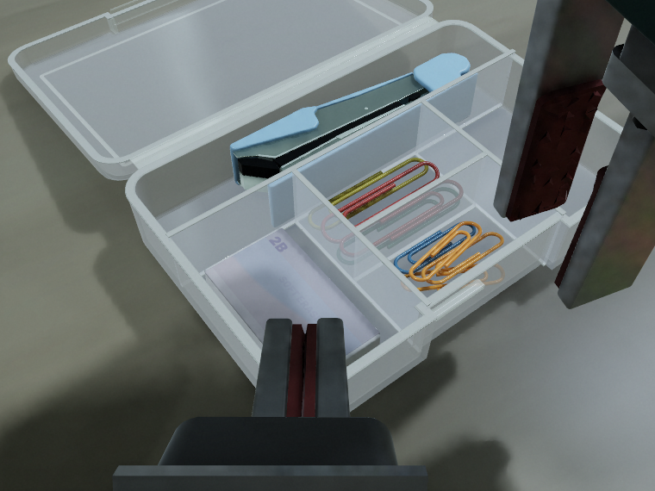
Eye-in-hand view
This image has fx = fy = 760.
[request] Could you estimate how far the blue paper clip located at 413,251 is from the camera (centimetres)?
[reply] about 24.0 cm
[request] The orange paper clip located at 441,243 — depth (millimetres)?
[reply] about 239 mm
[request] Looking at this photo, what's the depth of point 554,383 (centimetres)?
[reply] about 21.7 cm
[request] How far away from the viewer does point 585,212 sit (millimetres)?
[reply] about 159 mm
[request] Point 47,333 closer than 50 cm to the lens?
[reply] yes
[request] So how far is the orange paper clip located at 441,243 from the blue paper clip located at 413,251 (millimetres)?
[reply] about 9 mm
